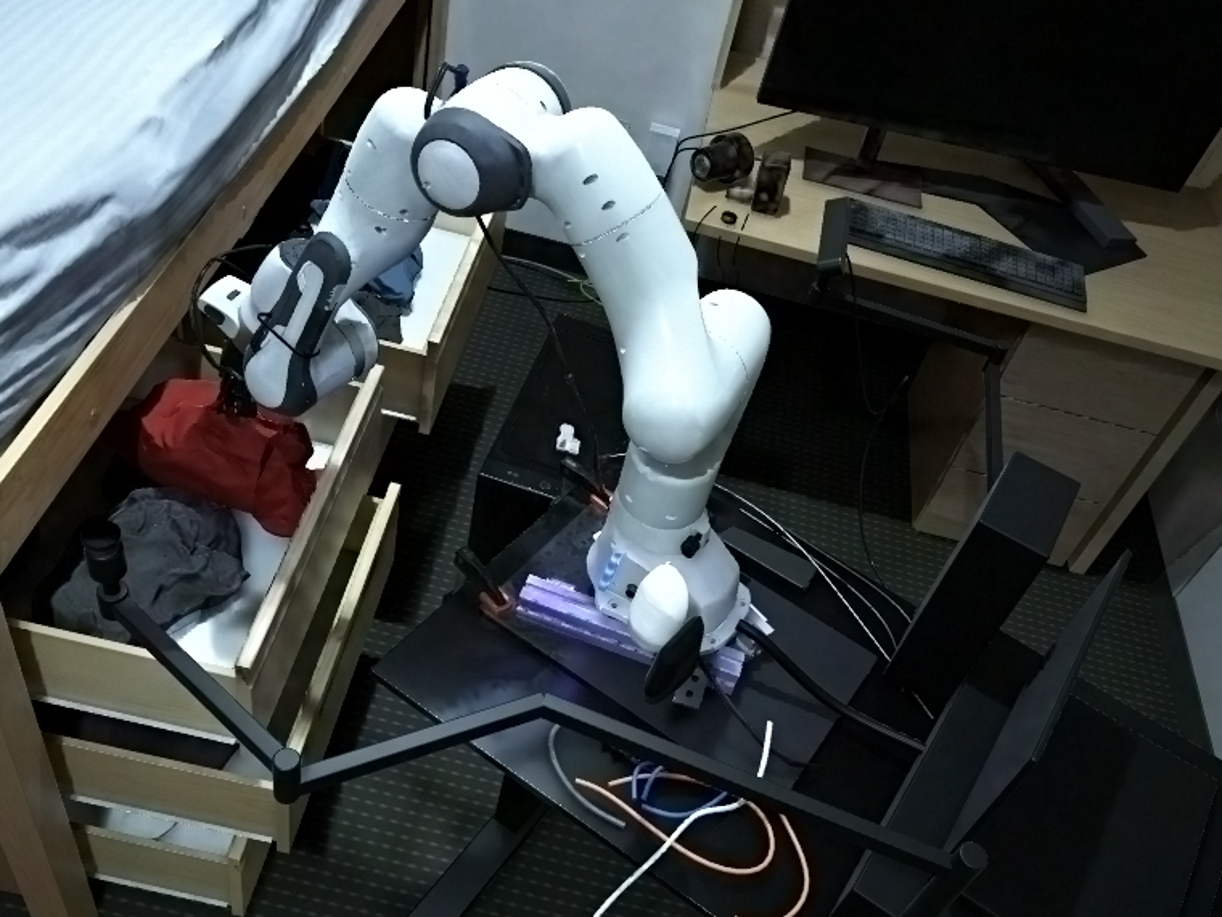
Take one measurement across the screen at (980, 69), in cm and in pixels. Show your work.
Real size ≈ 94.9 cm
Opposite edges: (781, 19), (1220, 129)
Size in pixels = √((1220 − 781)² + (129 − 19)²) = 453 px
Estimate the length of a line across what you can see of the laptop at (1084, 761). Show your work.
Real size ≈ 27.1 cm
Opposite edges: (1006, 722), (1205, 822)
Size in pixels = √((1205 − 1006)² + (822 − 722)²) = 223 px
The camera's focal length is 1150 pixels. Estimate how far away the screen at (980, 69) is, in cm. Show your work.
Depth = focal length × real size / size in pixels = 1150 × 94.9 / 453 = 240.9 cm
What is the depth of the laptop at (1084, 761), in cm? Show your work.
Depth = focal length × real size / size in pixels = 1150 × 27.1 / 223 = 139.8 cm
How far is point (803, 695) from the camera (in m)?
1.496
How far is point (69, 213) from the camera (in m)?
1.279
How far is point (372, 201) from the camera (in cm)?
121.9
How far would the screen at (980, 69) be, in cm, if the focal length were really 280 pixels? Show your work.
Depth = focal length × real size / size in pixels = 280 × 94.9 / 453 = 58.7 cm
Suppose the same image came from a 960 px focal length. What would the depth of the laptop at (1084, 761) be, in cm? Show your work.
Depth = focal length × real size / size in pixels = 960 × 27.1 / 223 = 116.7 cm
